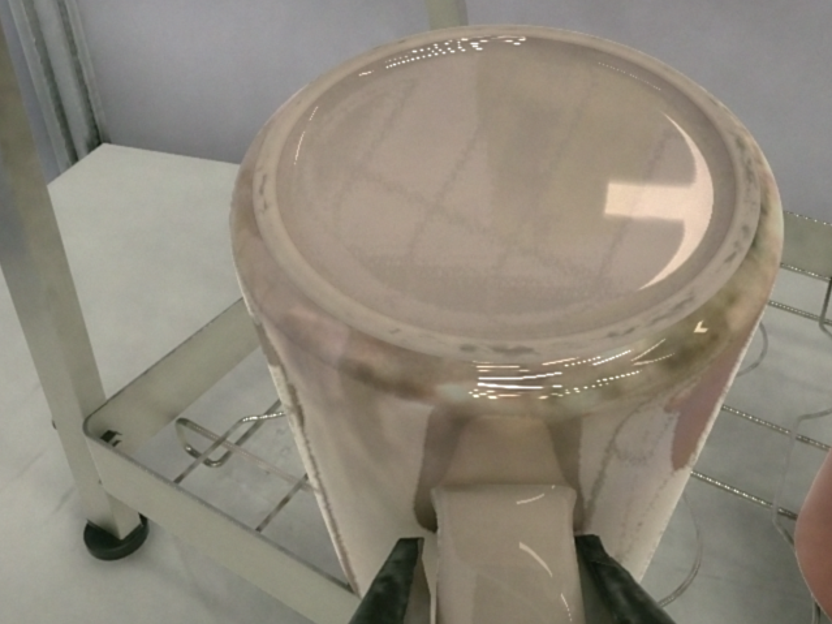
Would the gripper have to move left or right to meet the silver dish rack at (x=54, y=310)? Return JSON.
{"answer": "left"}
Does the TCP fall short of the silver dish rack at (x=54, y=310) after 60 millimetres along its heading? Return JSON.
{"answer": true}
